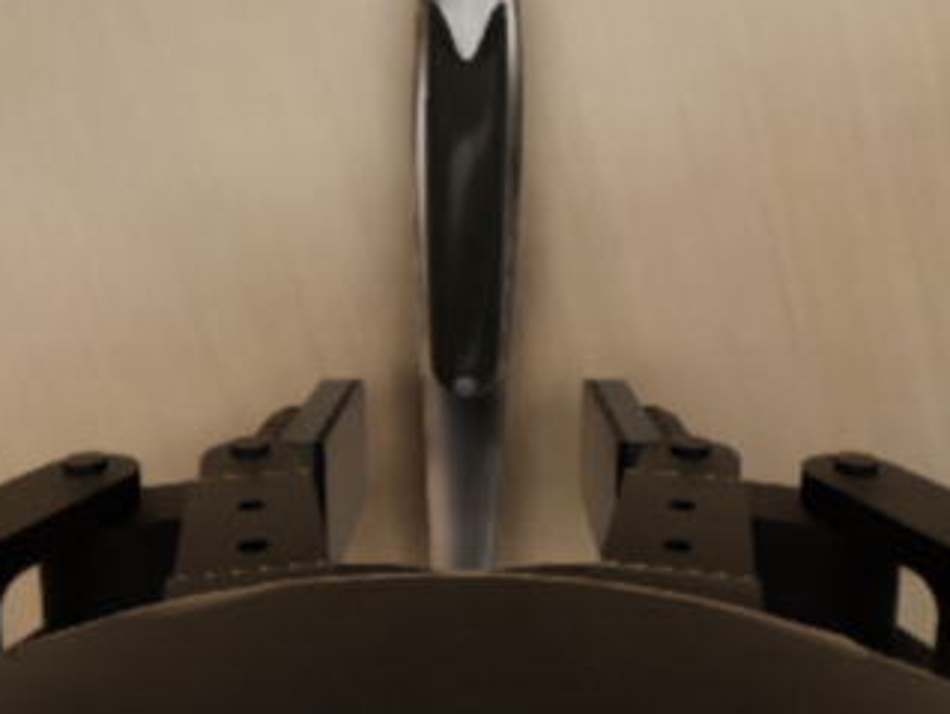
The TCP reaches the silver ladle after a tool-frame translation of 2 mm to the left, 37 mm up and 13 mm forward.
The photo places pixel column 790, row 37 at a depth of 176 mm.
The alignment correction needed for pixel column 790, row 37 in the gripper frame is 60 mm to the right and 70 mm up.
